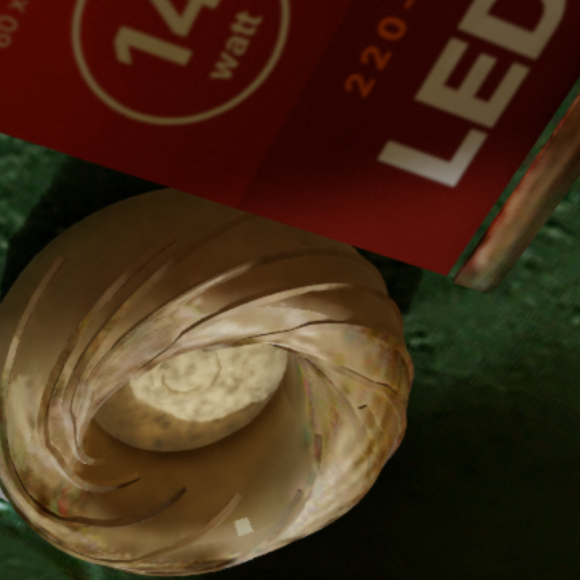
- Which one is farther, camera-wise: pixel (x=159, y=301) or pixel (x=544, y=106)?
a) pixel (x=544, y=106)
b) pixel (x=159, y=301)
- b)
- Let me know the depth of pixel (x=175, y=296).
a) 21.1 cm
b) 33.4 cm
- a)
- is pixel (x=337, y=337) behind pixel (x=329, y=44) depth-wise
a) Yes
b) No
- a)
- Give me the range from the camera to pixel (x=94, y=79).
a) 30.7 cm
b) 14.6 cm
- b)
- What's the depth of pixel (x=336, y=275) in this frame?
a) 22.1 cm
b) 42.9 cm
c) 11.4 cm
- a)
